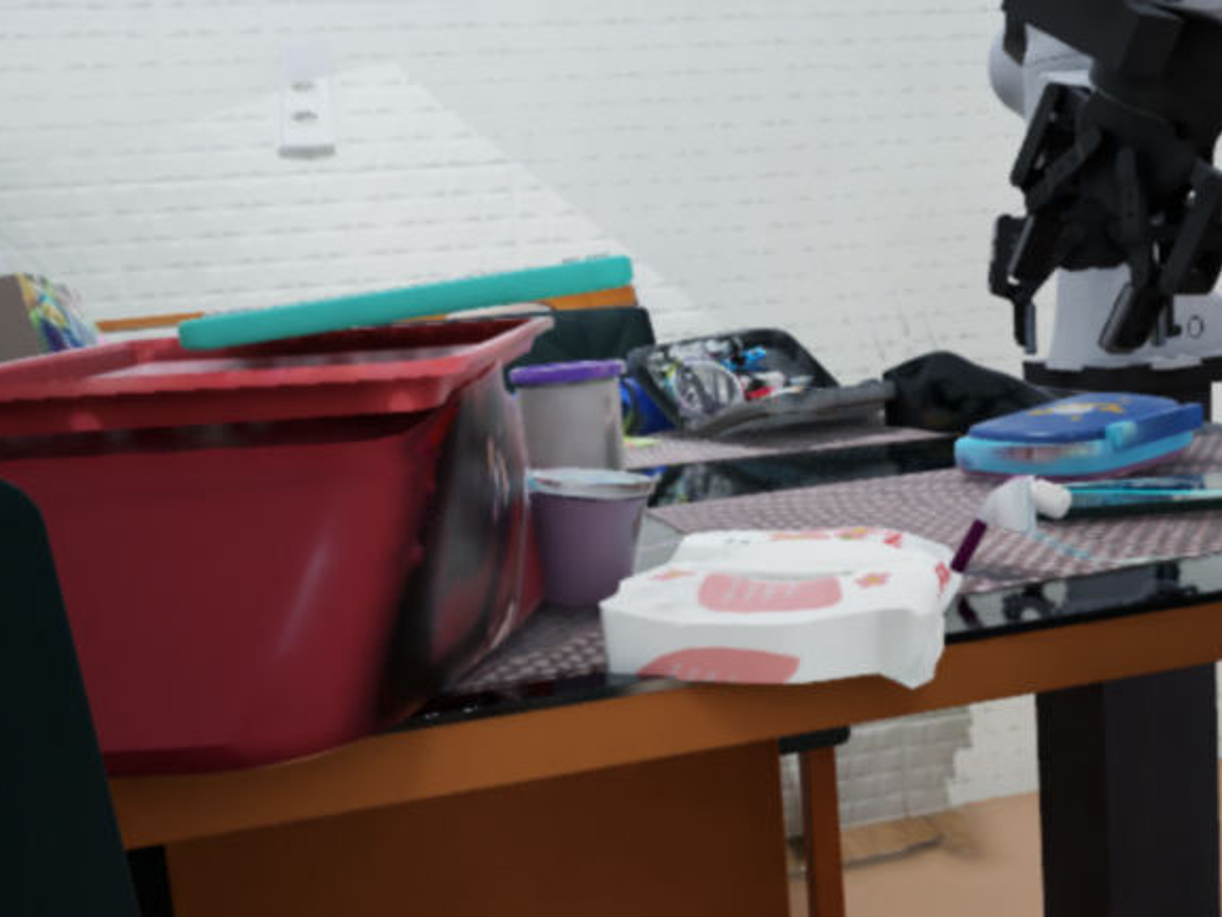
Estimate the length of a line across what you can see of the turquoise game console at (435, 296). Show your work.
Real size ≈ 21.7 cm
Opposite edges: (178, 336), (632, 267)
Apparent size = sqrt((632 - 178)^2 + (336 - 267)^2) = 459 px
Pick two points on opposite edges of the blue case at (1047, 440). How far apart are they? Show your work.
Real size ≈ 15.4 cm
Opposite edges: (955, 448), (1194, 429)
Apparent size = sqrt((1194 - 955)^2 + (448 - 429)^2) = 240 px
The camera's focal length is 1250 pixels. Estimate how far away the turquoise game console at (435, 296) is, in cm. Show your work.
Depth = focal length * real size / apparent size = 1250 * 21.7 / 459 = 59.1 cm
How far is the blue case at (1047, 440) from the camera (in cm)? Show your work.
Depth = focal length * real size / apparent size = 1250 * 15.4 / 240 = 80.2 cm
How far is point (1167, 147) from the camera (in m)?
0.598
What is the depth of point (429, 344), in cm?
67.0
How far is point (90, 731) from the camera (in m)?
0.183
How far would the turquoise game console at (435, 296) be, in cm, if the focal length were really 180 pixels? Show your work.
Depth = focal length * real size / apparent size = 180 * 21.7 / 459 = 8.5 cm
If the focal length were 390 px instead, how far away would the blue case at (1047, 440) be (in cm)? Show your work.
Depth = focal length * real size / apparent size = 390 * 15.4 / 240 = 25.0 cm
